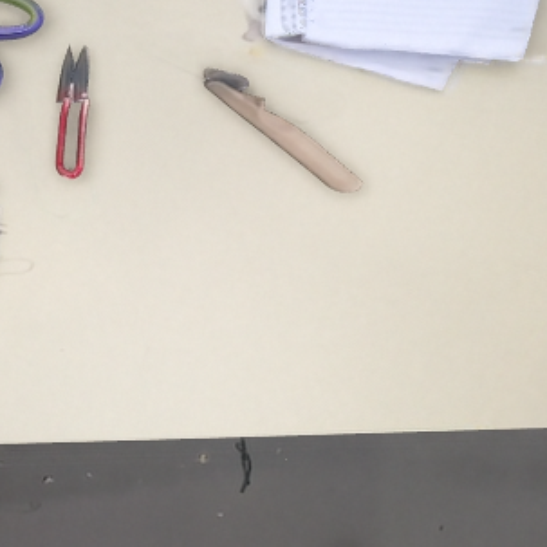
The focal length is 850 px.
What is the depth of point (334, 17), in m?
0.697
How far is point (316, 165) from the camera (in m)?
0.697
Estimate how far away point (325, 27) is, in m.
0.694
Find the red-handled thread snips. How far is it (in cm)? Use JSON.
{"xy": [76, 87], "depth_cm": 68.0}
